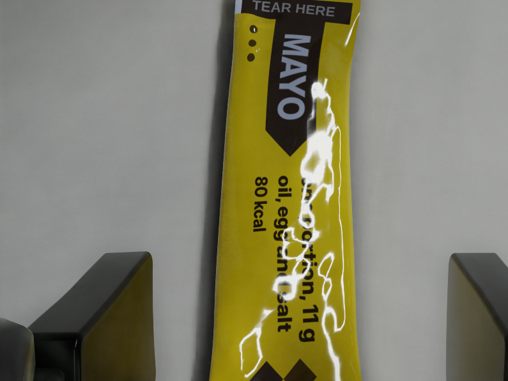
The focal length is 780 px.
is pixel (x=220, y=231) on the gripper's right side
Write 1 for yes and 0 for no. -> 0
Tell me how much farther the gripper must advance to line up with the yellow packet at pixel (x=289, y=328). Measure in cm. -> 2.6cm
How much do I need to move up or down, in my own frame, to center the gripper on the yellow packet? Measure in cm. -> down by 1.2cm
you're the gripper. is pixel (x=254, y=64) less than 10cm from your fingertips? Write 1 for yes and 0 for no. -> 1
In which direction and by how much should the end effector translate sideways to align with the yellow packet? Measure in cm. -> left by 0.3cm
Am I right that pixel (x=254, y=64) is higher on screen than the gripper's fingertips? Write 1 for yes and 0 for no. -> 1
